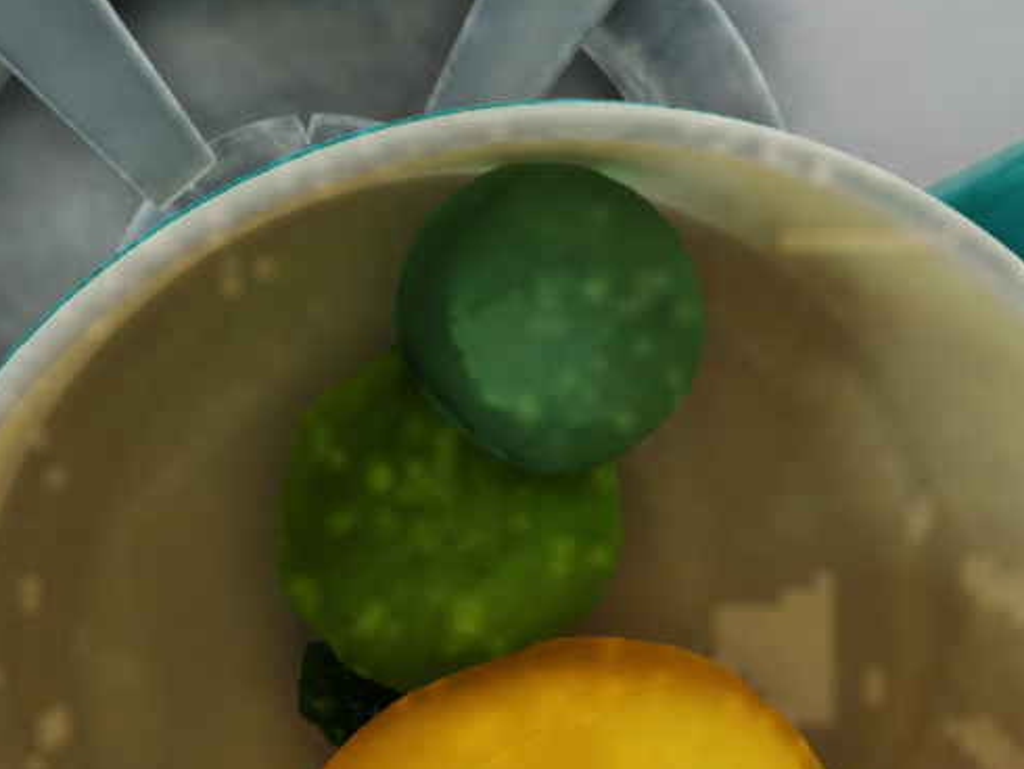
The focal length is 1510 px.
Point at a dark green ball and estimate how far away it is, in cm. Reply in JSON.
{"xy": [527, 301], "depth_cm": 13.4}
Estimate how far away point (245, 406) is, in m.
0.175
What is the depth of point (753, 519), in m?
0.187
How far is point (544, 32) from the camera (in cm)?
17.3
